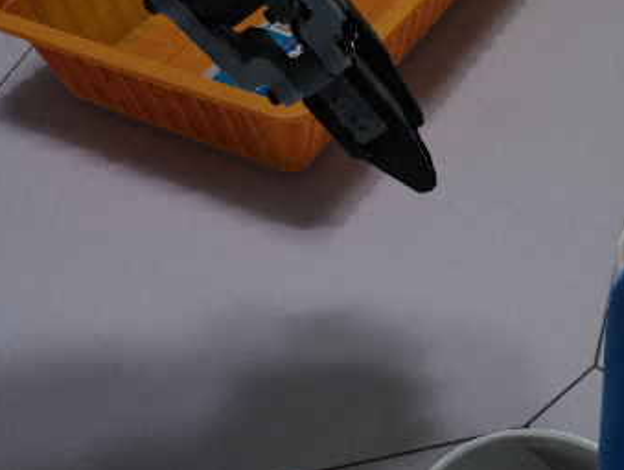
distance from the surface at 324,61 to the surface at 194,104: 23.7 centimetres
d(the surface at 289,150, the surface at 317,89): 21.4 centimetres
the surface at 289,150 depth estimate: 54.1 centimetres
depth at the surface at 332,10: 31.2 centimetres
the surface at 332,10 to the surface at 363,91 straight line: 3.6 centimetres
more remote of the surface at 194,104 and the surface at 324,61: the surface at 194,104
the surface at 363,91 z distance from camera: 34.1 centimetres
the surface at 170,11 depth: 30.5 centimetres
